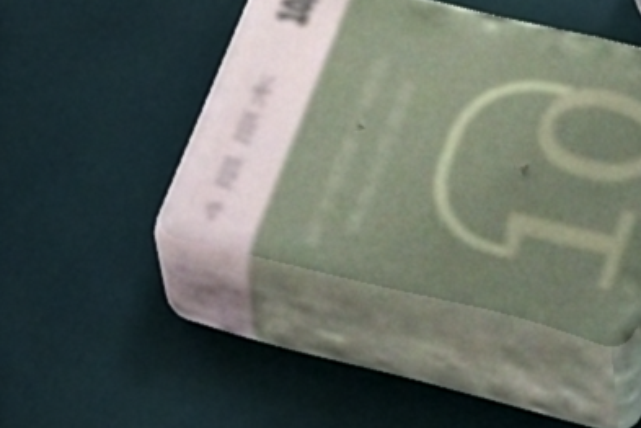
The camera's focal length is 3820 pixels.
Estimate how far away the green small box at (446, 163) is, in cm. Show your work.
Physical span ≈ 5.4 cm
Edge pixels: (393, 373), (485, 13)
Apparent span = √((485 - 393)² + (373 - 13)²) = 372 px
Depth = focal length × physical span / apparent span = 3820 × 5.4 / 372 = 55.5 cm
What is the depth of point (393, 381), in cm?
55.2
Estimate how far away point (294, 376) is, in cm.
55.3
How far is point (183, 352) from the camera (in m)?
0.556
